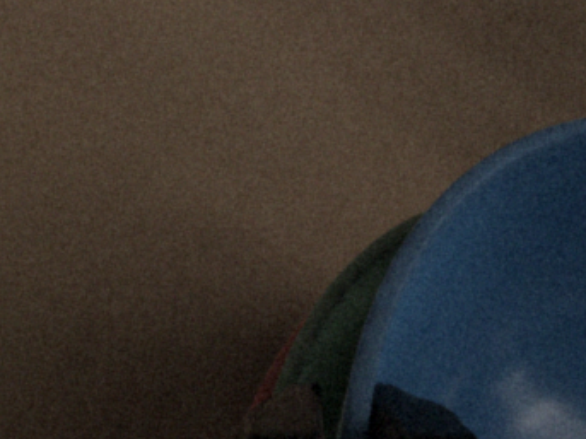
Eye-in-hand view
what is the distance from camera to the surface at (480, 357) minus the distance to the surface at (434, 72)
-129 millimetres
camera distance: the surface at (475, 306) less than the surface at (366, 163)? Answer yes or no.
yes
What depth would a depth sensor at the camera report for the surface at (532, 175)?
119 millimetres
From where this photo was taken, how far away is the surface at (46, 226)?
203 millimetres
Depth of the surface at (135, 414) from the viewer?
185 millimetres
